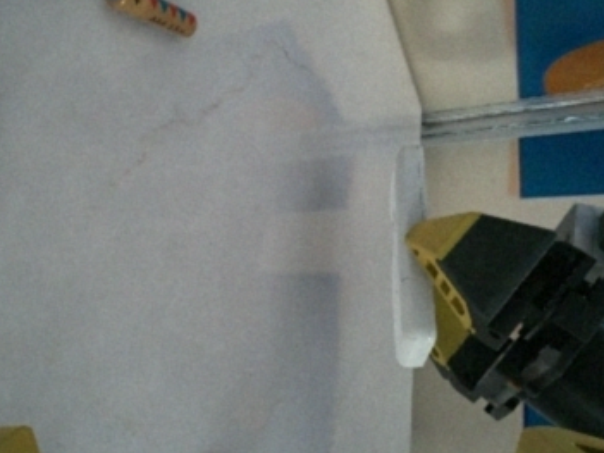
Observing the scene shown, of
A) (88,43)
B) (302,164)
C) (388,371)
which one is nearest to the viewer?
(88,43)

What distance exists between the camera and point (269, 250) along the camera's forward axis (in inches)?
11.37

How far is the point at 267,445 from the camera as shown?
277mm

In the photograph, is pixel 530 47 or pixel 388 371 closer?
pixel 388 371

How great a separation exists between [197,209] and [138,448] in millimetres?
100

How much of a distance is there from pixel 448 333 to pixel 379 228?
214 millimetres

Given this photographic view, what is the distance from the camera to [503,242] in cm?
25.9

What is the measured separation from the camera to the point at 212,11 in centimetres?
24.3

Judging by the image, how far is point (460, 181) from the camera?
0.800 meters

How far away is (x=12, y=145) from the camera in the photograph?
0.457ft

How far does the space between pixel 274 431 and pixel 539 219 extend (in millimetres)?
583

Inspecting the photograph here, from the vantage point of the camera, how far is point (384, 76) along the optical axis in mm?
568

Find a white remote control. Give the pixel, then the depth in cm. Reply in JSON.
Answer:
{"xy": [405, 202], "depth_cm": 30.7}

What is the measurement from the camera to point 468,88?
0.756m

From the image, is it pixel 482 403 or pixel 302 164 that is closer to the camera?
pixel 302 164

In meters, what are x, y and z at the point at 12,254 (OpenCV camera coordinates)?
(-0.081, 0.008, 0.137)

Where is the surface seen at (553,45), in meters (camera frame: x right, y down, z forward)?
(0.307, -0.221, 0.662)

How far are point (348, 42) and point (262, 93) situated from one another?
189mm
